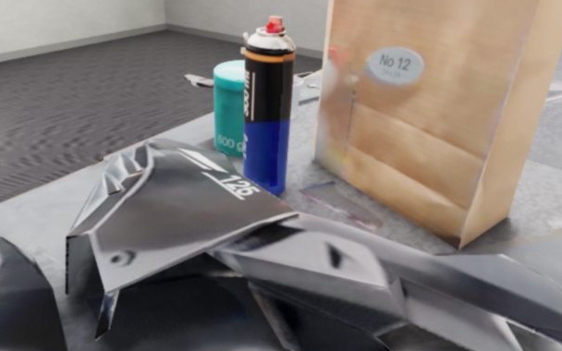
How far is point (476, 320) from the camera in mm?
369

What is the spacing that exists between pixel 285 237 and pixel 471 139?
0.23m

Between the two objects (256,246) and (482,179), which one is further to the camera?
(482,179)

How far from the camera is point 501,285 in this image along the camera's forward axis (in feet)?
1.28

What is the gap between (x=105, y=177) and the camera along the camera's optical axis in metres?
0.47

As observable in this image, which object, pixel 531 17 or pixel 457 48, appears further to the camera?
pixel 457 48

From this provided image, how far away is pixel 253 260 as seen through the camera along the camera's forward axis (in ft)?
1.18

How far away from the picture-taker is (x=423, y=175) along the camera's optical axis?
0.51m

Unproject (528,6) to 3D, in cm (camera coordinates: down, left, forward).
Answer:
(-14.8, -21.6, 37.6)

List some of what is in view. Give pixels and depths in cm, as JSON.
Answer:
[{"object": "spray can", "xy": [264, 92], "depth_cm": 50.8}, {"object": "motorcycle side cover", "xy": [6, 344], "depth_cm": 32.4}]

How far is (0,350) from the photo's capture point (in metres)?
0.32

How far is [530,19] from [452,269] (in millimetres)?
231

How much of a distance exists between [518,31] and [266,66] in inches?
9.96

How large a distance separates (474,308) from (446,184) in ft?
0.53

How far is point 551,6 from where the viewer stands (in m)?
0.42

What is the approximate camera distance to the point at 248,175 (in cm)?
57.7

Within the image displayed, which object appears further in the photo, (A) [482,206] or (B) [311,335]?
(A) [482,206]

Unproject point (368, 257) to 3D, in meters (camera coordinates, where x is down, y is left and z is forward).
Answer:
(0.074, -0.079, 0.392)
